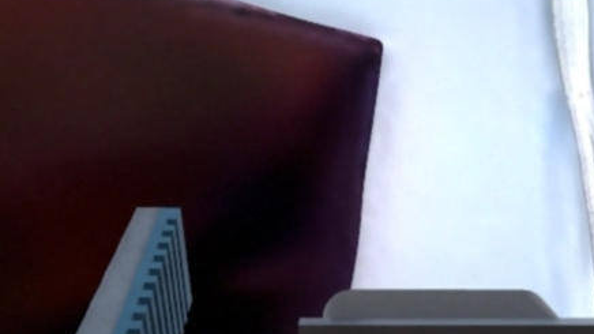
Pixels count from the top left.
Seen from the wrist camera, the white cord is offset from the fingertips by 6 centimeters right.
The Euclidean distance from the gripper fingertips to the spot at (67, 143) is 11 centimeters.
Straight-line range from the fingertips to the spot at (102, 128): 11 centimeters.
Projected onto the approach axis, the distance from the fingertips to the white cord comes to 8 centimeters.
